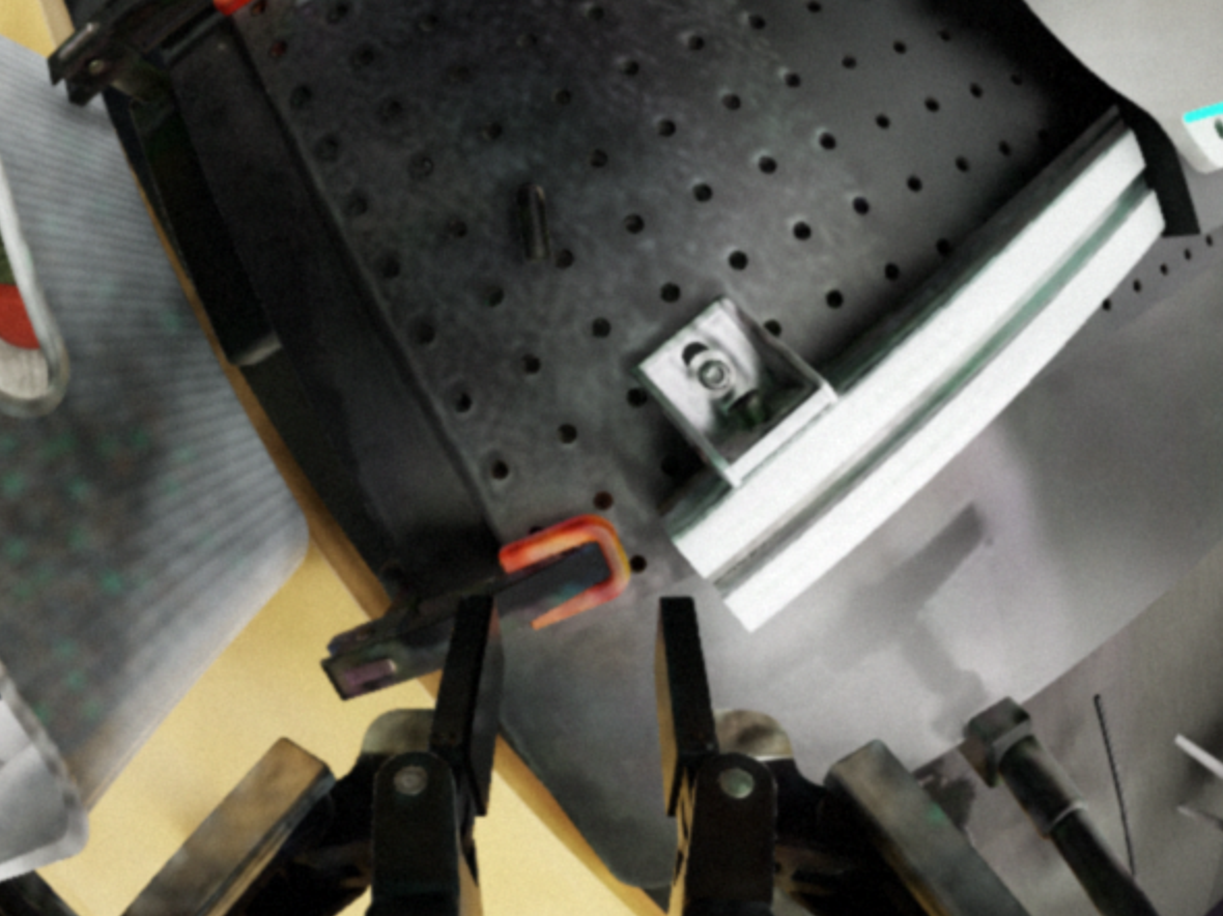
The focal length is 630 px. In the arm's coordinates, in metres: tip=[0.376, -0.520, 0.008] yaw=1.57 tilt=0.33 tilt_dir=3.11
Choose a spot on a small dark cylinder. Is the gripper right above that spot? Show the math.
Small dark cylinder: at (533, 224)
Spot straight below the gripper: (582, 524)
Error right in the picture ≈ -0.015 m
Error up in the picture ≈ 0.094 m
Picture right, in the arm's axes = (cos(yaw), sin(yaw)) = (cos(1.57), sin(1.57)) = (0.001, 1.000)
Picture up, in the arm's axes = (-sin(yaw), cos(yaw)) = (-1.000, 0.001)
Move = error right · picture right + error up · picture up = -0.015 · (0.001, 1.000) + 0.094 · (-1.000, 0.001) = (-0.094, -0.015) m
New position = tip + move = (0.376, -0.520) + (-0.094, -0.015) = (0.282, -0.535) m
Distance to move = √((-0.094)² + (-0.015)²) = 0.095 m
Lined up (within 0.02 m)? 0.095 ≥ 0.02, so no
